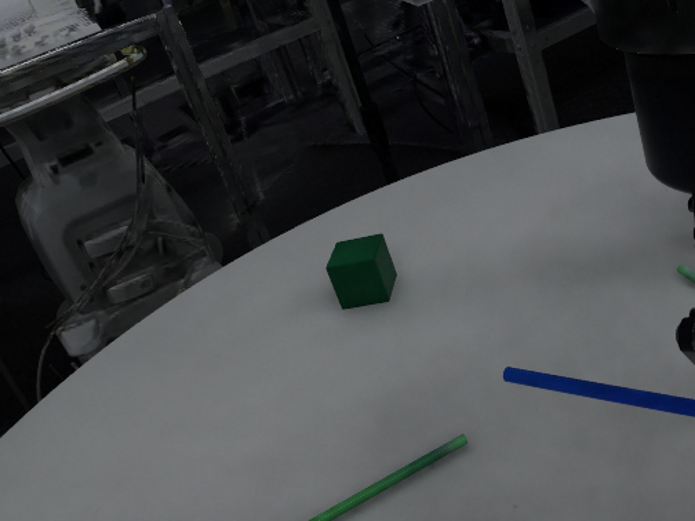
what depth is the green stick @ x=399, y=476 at ~609 mm
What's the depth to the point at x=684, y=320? ~285 mm
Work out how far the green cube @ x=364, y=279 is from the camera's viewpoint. ~822 mm
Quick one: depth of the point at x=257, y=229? ~2074 mm
